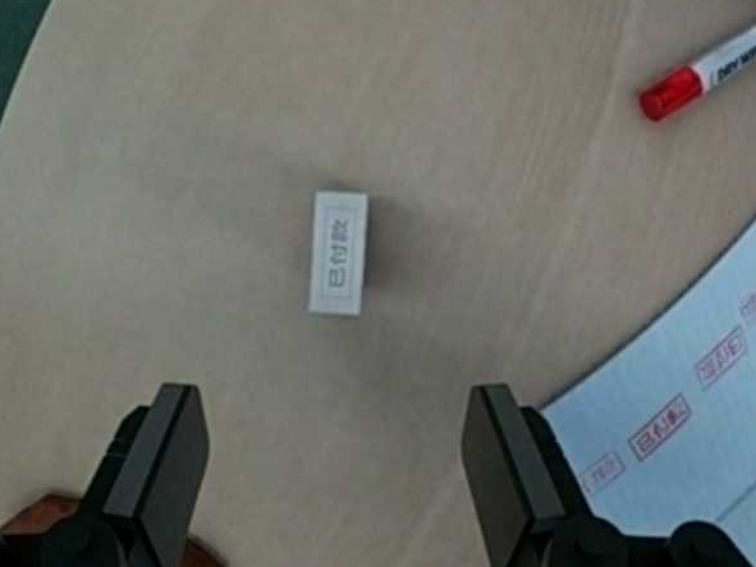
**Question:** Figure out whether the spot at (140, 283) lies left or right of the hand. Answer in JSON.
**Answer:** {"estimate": "left"}

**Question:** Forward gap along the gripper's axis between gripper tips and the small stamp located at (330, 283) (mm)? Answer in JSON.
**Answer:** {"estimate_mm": 47}

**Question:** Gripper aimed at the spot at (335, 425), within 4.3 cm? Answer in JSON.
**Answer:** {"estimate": false}

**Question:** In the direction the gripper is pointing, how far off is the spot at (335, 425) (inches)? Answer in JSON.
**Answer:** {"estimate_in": 3.4}

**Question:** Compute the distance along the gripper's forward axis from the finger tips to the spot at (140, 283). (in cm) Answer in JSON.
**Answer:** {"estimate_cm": 10.8}

